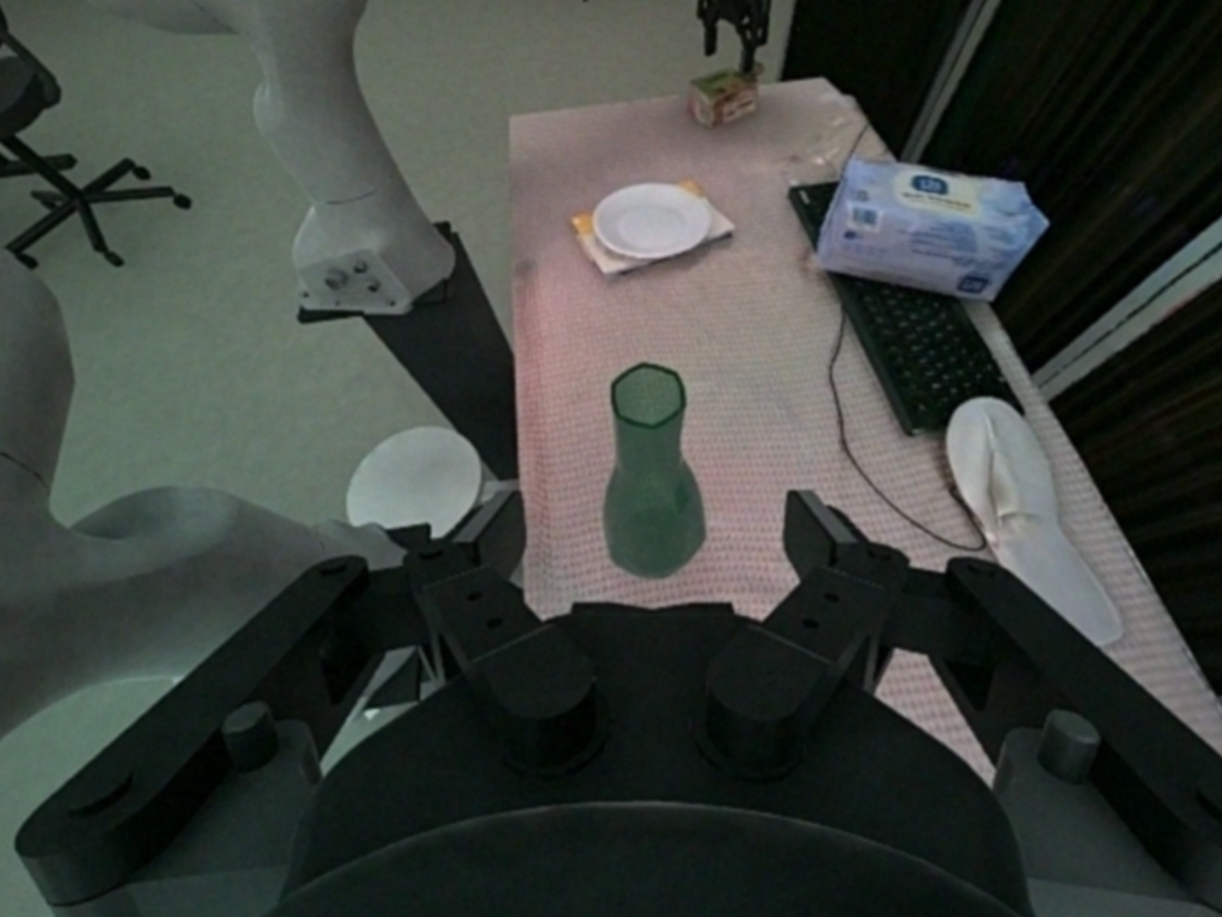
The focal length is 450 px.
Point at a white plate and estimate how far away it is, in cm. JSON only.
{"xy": [683, 217], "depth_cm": 68.4}
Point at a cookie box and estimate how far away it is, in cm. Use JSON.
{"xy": [711, 92], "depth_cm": 78.0}
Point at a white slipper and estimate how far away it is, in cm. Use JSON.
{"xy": [1021, 478], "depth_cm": 48.0}
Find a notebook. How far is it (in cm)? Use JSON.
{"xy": [612, 263], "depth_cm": 64.4}
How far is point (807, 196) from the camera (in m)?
0.695
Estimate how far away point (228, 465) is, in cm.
137.2
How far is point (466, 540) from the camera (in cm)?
11.0
